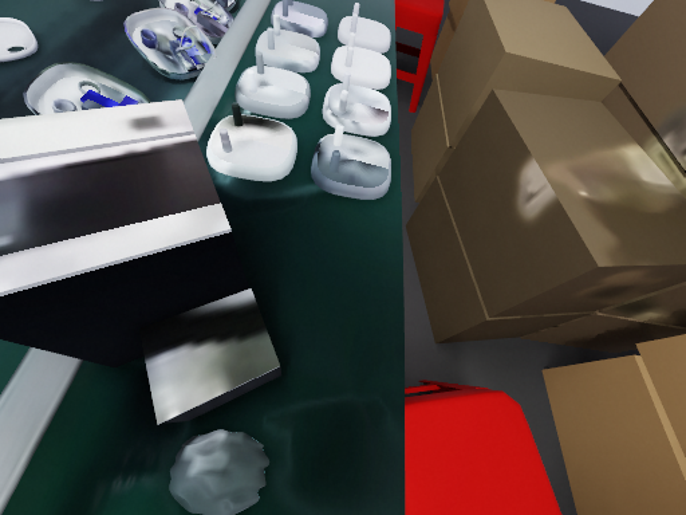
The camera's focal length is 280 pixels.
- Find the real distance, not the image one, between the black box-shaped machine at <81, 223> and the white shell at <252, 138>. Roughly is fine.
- approx 0.27 m
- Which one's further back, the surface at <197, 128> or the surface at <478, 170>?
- The surface at <478, 170>.
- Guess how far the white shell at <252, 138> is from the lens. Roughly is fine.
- Roughly 0.36 m.
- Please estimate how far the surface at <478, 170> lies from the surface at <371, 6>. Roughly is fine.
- Close to 0.51 m.
